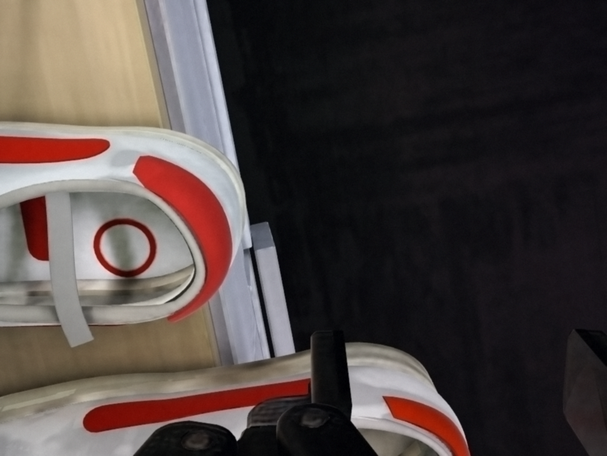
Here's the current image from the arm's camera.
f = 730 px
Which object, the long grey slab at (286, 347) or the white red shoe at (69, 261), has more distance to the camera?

long grey slab

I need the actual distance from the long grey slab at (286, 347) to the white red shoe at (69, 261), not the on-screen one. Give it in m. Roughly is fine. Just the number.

0.76

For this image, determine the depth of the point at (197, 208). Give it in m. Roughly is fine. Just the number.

0.23

